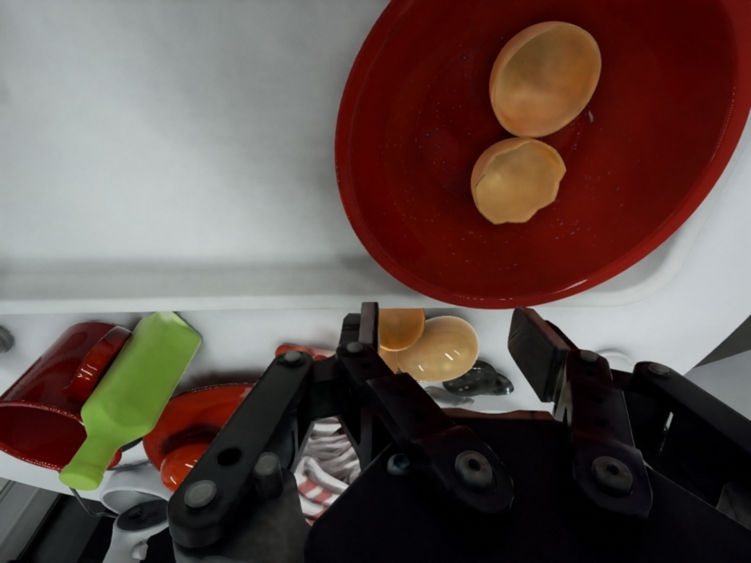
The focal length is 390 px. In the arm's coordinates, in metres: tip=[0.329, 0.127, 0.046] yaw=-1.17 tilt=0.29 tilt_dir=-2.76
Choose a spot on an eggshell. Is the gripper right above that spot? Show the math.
Eggshell: pixel (520, 186)
Spot straight below the gripper: (428, 245)
Offset right in the picture ≈ 0.049 m
Offset up in the picture ≈ 0.030 m
Picture right, in the arm's axes = (cos(yaw), sin(yaw)) = (cos(-1.17), sin(-1.17)) = (0.390, -0.921)
Picture up, in the arm's axes = (-sin(yaw), cos(yaw)) = (0.921, 0.390)
Move = offset right × picture right + offset up × picture up = 0.049 × (0.390, -0.921) + 0.030 × (0.921, 0.390) = (0.047, -0.033) m
New position = tip + move = (0.329, 0.127) + (0.047, -0.033) = (0.376, 0.094) m
Distance to move = √(0.047² + (-0.033)²) = 0.057 m
Lined up (within 0.02 m)? 0.057 ≥ 0.02, so no
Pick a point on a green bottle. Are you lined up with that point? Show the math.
Green bottle: pixel (136, 385)
Spot straight below the gripper: (428, 245)
Offset right in the picture ≈ -0.181 m
Offset up in the picture ≈ -0.097 m
Picture right, in the arm's axes = (cos(yaw), sin(yaw)) = (cos(-1.17), sin(-1.17)) = (0.390, -0.921)
Picture up, in the arm's axes = (-sin(yaw), cos(yaw)) = (0.921, 0.390)
Move = offset right × picture right + offset up × picture up = -0.181 × (0.390, -0.921) + (-0.097) × (0.921, 0.390) = (-0.160, 0.129) m
New position = tip + move = (0.329, 0.127) + (-0.160, 0.129) = (0.169, 0.256) m
Distance to move = √((-0.160)² + 0.129²) = 0.206 m
Lined up (within 0.02 m)? 0.206 ≥ 0.02, so no
